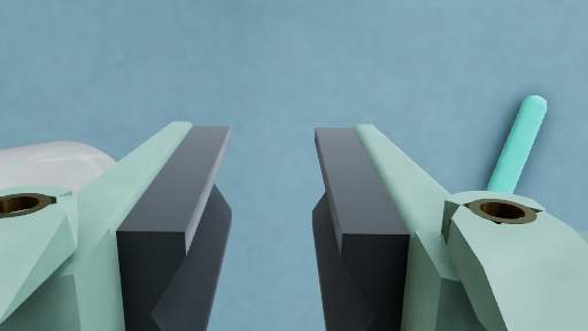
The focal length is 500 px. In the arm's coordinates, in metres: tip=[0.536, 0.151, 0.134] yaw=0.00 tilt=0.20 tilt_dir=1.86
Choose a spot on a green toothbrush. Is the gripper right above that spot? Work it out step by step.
Green toothbrush: at (521, 135)
Going straight down, the gripper lands at: (294, 136)
Gap right in the picture ≈ 0.102 m
Gap up in the picture ≈ 0.003 m
Picture right, in the arm's axes = (cos(yaw), sin(yaw)) = (cos(0.00), sin(0.00)) = (1.000, 0.000)
Picture up, in the arm's axes = (-sin(yaw), cos(yaw)) = (0.000, 1.000)
Move = gap right · picture right + gap up · picture up = 0.102 · (1.000, 0.000) + 0.003 · (0.000, 1.000) = (0.102, 0.003) m
New position = tip + move = (0.536, 0.151) + (0.102, 0.003) = (0.638, 0.154) m
Length of the move = √(0.102² + 0.003²) = 0.102 m
Lined up (within 0.02 m)? 0.102 ≥ 0.02, so no
